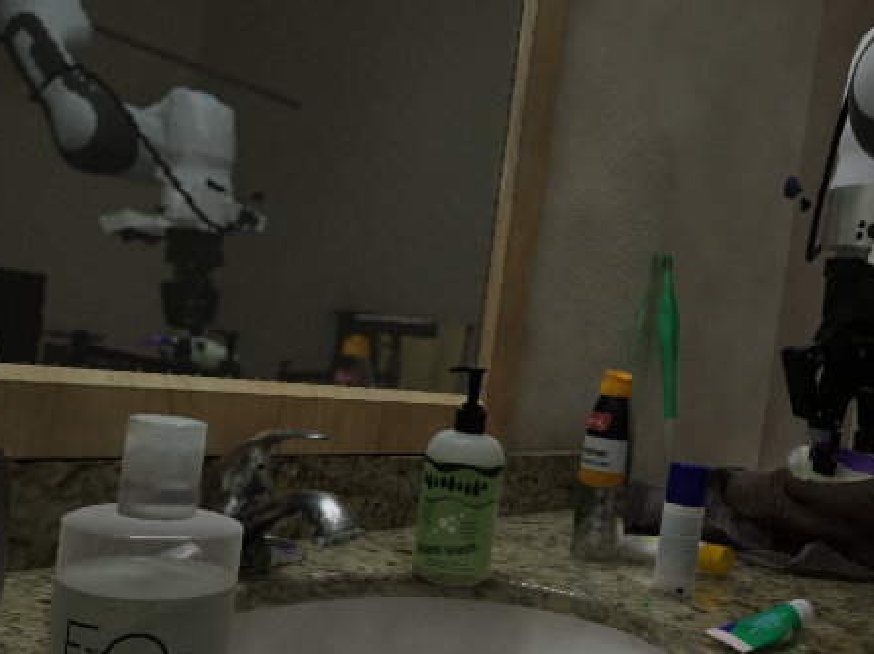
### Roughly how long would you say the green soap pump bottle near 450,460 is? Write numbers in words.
five inches

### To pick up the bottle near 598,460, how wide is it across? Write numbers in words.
two inches

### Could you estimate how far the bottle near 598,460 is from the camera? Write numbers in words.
thirty-six inches

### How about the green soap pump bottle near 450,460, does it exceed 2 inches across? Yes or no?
yes

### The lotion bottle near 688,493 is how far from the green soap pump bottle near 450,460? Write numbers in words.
nine inches

